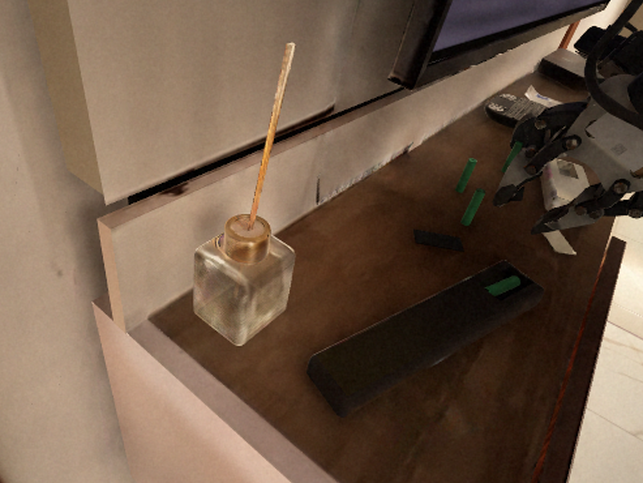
In this photo, of the spot at x=431, y=246 and the glass reed diffuser bottle seen at x=241, y=285, the one closer to the camera is the glass reed diffuser bottle seen at x=241, y=285.
A straight line from the glass reed diffuser bottle seen at x=241, y=285 to the black remote control seen at x=389, y=364 would be 11.7 centimeters long.
Depth-wise, of the black remote control seen at x=389, y=364 and the spot at x=328, y=247, the nearer is the black remote control seen at x=389, y=364.
The spot at x=527, y=440 has a depth from the camera of 30.0 centimeters.
Measured from the camera, the farther of the spot at x=570, y=466 and the black remote battery cover seen at x=454, y=244 is the black remote battery cover seen at x=454, y=244.
From the look of it, the spot at x=552, y=244 is 49.8 centimeters from the camera.
Out of the spot at x=381, y=171 and the spot at x=511, y=119, closest to the camera is the spot at x=381, y=171.
